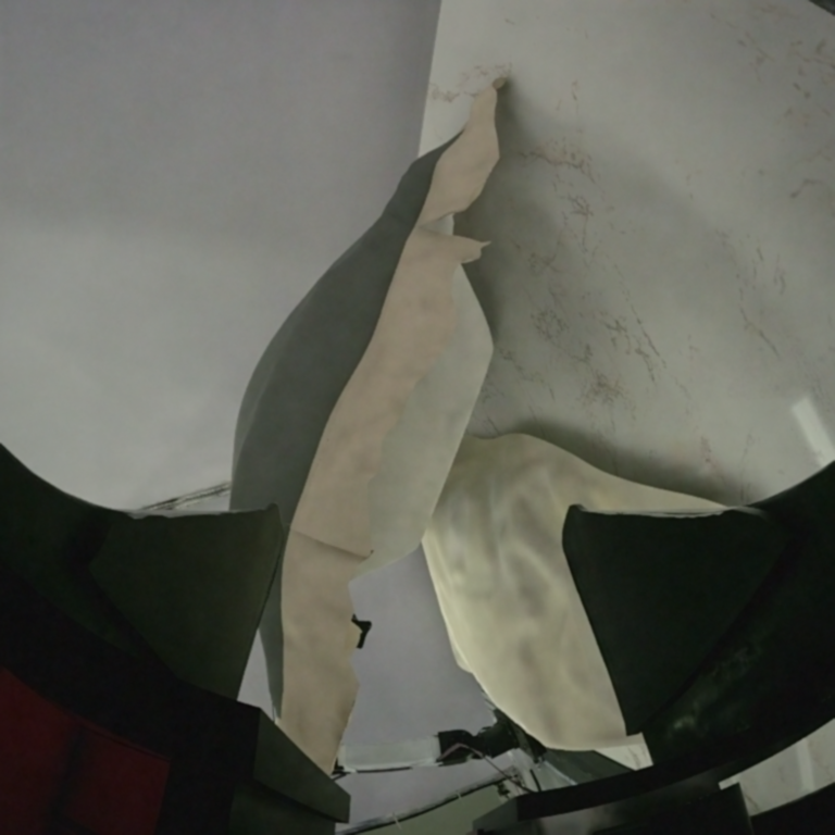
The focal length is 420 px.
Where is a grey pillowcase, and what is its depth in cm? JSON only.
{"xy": [384, 375], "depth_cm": 20.3}
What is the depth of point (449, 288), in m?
0.211
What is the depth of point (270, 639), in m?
0.170
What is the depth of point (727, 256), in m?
0.145
